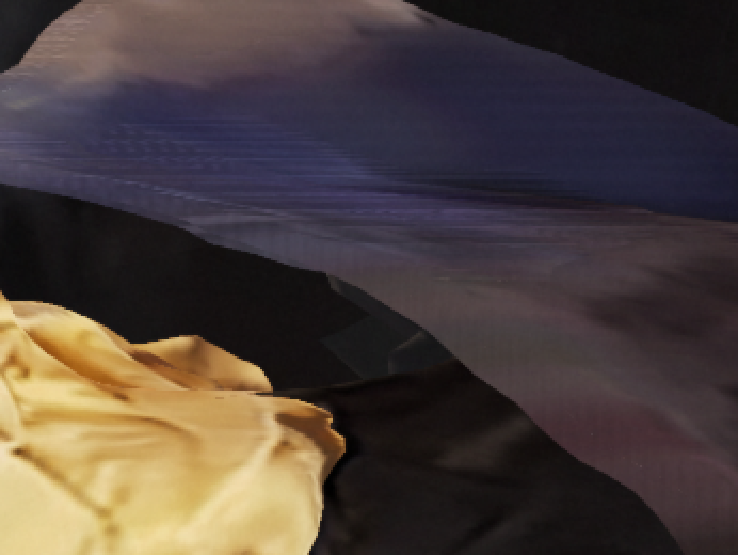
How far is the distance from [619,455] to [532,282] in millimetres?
58

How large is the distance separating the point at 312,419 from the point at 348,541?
1.59 inches

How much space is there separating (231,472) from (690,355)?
89mm

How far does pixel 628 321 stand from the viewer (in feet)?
2.035

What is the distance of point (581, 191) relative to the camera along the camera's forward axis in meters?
0.784

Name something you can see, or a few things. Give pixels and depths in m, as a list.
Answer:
- dark garment (333, 105): 0.820 m

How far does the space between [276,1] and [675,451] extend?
298 mm

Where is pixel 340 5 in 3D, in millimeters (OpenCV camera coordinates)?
(-7, -66, 854)

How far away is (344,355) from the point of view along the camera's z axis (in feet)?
2.995

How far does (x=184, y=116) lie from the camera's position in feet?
2.685

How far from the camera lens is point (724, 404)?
1.956 ft

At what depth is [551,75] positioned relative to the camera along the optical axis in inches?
32.63

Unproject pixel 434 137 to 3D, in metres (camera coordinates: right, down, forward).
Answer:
(0.015, -0.032, 0.808)

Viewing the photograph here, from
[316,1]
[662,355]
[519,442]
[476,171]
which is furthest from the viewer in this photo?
[316,1]

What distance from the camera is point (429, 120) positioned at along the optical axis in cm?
81.3

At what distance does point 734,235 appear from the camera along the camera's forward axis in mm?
655

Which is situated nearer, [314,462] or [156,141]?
[314,462]

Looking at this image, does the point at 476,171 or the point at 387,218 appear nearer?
the point at 387,218
